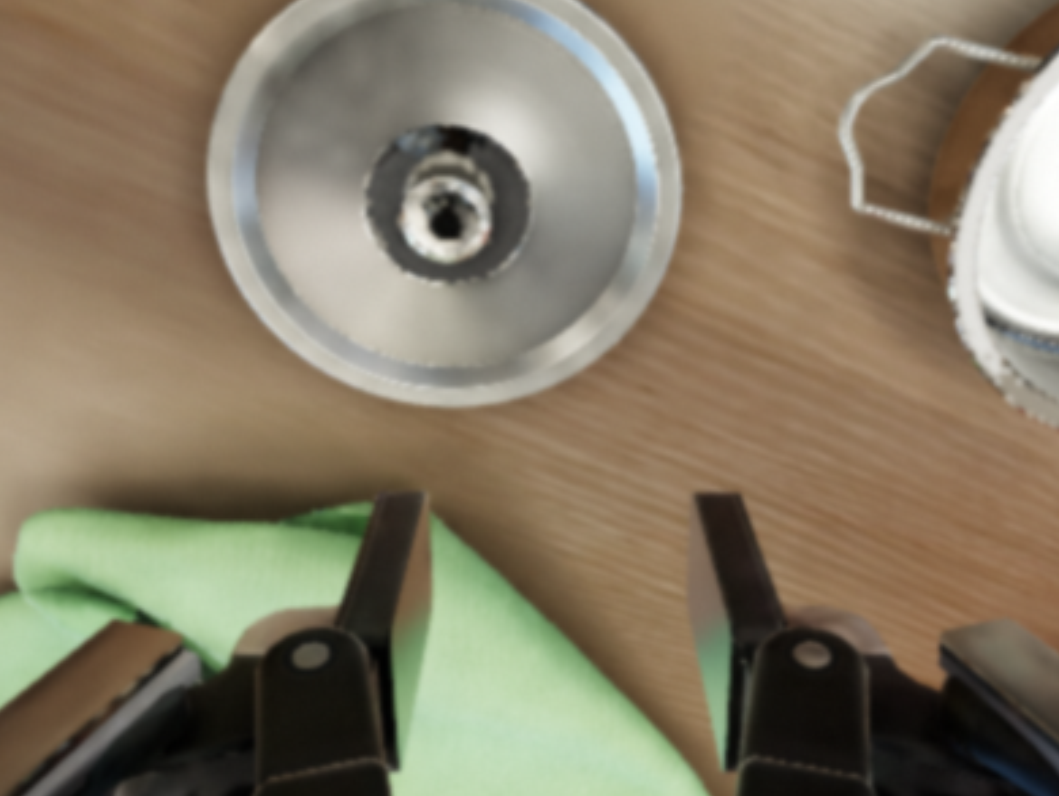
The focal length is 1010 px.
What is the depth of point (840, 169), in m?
0.216
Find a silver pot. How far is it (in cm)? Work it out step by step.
Position in the image: (1046, 169)
Edge pixels: (1044, 11), (1044, 423)
Apparent span = 423 - 11 = 412 px
Real span ≈ 8.2 cm
Depth = focal length × real span / apparent span = 1010 × 8.2 / 412 = 20.1 cm
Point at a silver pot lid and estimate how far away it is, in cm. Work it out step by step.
Position in the image: (495, 153)
Edge pixels: (206, 180), (681, 180)
Apparent span = 681 - 206 = 475 px
Real span ≈ 9.8 cm
Depth = focal length × real span / apparent span = 1010 × 9.8 / 475 = 20.8 cm
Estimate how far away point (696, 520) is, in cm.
14.7
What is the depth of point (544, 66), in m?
0.201
